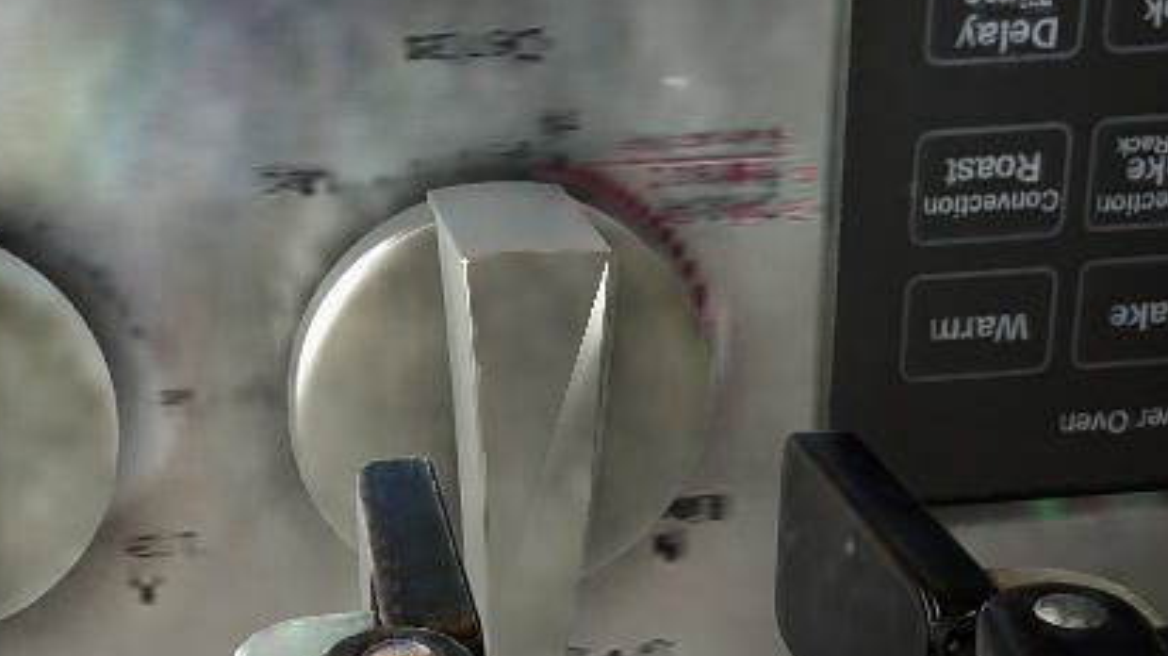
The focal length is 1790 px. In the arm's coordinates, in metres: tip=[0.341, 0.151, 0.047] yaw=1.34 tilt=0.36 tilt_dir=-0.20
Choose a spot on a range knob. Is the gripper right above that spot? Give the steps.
Range knob: at (538, 289)
Spot straight below the gripper: (556, 377)
Offset right in the image ≈ -0.001 m
Offset up in the image ≈ 0.010 m
Image right, in the arm's axes = (cos(yaw), sin(yaw)) = (cos(1.34), sin(1.34)) = (0.229, 0.973)
Image up, in the arm's axes = (-sin(yaw), cos(yaw)) = (-0.973, 0.229)
Move = offset right × image right + offset up × image up = -0.001 × (0.229, 0.973) + 0.010 × (-0.973, 0.229) = (-0.010, 0.001) m
Target = tip + move = (0.341, 0.151) + (-0.010, 0.001) = (0.331, 0.152) m
Distance to move = √((-0.010)² + 0.001²) = 0.010 m
Lined up (within 0.02 m)? 0.010 < 0.02, so yes
